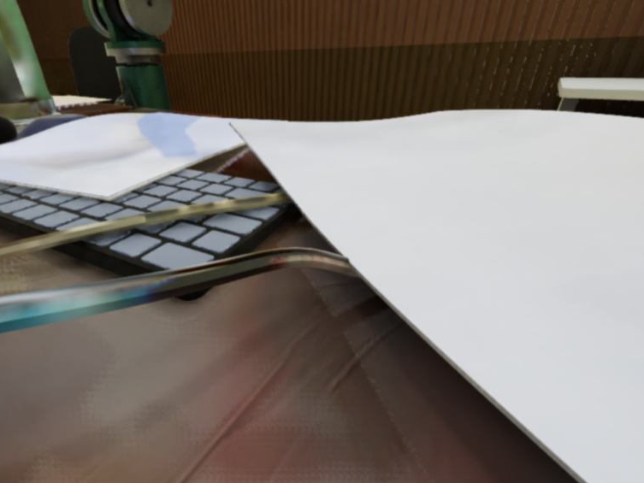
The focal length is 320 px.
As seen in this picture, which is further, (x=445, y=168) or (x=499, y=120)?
(x=499, y=120)

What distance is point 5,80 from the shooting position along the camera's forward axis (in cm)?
38.0

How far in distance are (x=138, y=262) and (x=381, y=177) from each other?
12.5 cm

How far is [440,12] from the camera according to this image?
113.1cm

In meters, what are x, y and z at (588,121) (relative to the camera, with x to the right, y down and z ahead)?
(0.160, -0.074, 0.221)

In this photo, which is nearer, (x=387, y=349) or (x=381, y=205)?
(x=387, y=349)

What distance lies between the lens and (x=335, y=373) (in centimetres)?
9.3

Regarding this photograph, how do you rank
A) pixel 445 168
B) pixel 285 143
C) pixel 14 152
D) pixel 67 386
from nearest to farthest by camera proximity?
pixel 67 386
pixel 445 168
pixel 285 143
pixel 14 152

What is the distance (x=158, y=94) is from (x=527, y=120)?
2.336 ft

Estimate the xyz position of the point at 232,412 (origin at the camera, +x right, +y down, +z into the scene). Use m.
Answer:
(-0.023, 0.043, 0.080)

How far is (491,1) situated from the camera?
3.529ft

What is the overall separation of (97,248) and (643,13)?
4.528 feet

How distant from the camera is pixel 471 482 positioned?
0.07m

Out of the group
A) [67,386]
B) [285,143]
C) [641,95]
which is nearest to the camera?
[67,386]

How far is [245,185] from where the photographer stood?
199 millimetres

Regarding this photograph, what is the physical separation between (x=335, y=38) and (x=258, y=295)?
1477mm

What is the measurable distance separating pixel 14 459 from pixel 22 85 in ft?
1.81

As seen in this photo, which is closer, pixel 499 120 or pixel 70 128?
pixel 499 120

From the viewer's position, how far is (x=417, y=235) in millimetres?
125

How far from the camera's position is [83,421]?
0.243 feet

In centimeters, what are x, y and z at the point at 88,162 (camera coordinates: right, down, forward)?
(-17.6, -5.9, 21.8)

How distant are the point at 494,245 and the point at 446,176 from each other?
0.225ft

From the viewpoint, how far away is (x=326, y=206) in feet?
0.49
